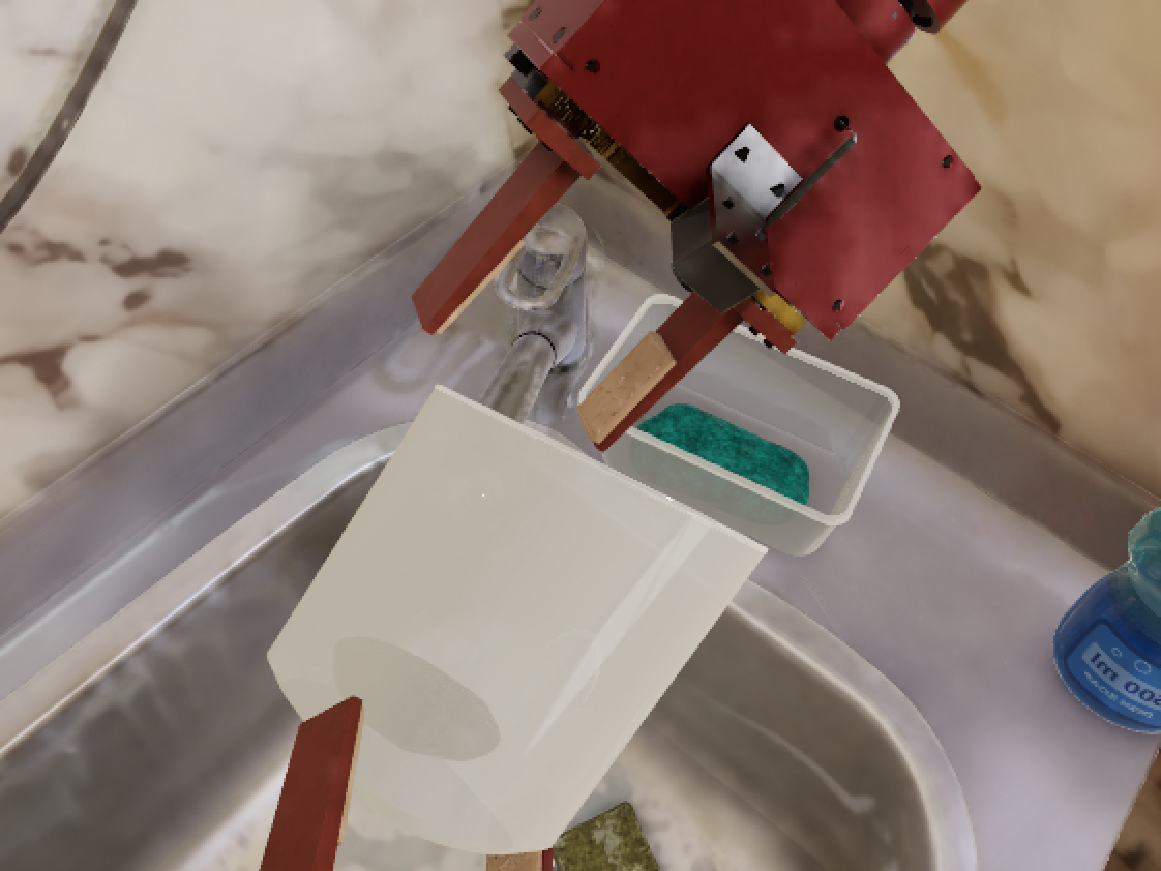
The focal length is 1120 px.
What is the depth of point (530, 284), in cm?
72.4
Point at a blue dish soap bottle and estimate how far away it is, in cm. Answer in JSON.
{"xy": [1159, 661], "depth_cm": 60.1}
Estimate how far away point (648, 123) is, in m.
0.320
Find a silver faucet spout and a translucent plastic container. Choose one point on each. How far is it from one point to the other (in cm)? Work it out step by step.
Silver faucet spout: at (543, 327), depth ≈ 70.3 cm
Translucent plastic container: at (537, 601), depth ≈ 31.0 cm
Offset in the image plane ≈ 9.3 cm
Depth offset = 70.3 - 31.0 = 39.3 cm
Straight-line distance = √(offset in the image plane² + depth offset²) = √(9.3² + 39.3²) = 40.4 cm
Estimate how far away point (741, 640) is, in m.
0.702
